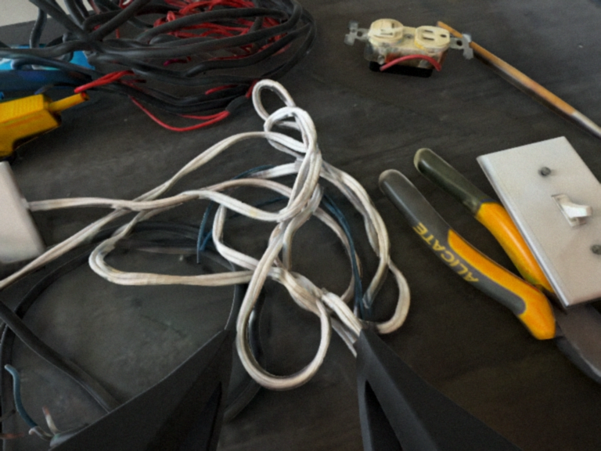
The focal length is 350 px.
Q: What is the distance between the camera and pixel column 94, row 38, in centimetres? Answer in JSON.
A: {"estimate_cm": 27.0}
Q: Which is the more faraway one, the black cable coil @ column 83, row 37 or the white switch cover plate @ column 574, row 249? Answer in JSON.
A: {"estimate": "black cable coil"}
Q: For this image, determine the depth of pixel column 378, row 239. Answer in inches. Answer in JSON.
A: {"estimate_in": 9.8}
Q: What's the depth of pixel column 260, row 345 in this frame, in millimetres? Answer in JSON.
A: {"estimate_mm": 211}
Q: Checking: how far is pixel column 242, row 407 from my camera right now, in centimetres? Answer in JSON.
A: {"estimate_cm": 20.6}
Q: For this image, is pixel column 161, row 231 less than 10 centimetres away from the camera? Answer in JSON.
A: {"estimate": false}
